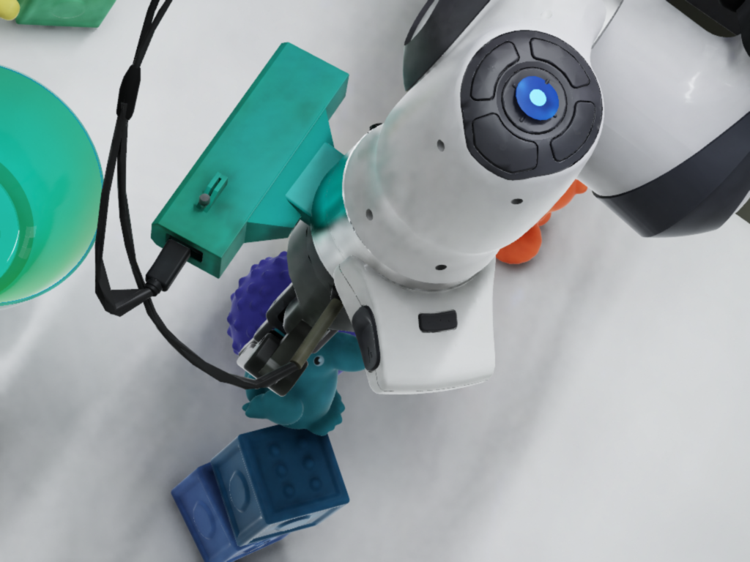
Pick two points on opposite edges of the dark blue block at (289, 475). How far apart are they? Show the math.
Real span ≈ 7.3 cm
Edge pixels: (221, 498), (336, 461)
Span in pixels = √((336 − 221)² + (498 − 461)²) = 121 px
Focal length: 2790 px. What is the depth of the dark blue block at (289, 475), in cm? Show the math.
Depth = focal length × real span / span in pixels = 2790 × 7.3 / 121 = 168.3 cm
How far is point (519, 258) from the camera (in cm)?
179.6
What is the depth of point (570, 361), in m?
1.80
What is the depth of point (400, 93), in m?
1.82
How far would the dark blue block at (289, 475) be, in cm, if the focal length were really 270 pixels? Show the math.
Depth = focal length × real span / span in pixels = 270 × 7.3 / 121 = 16.3 cm
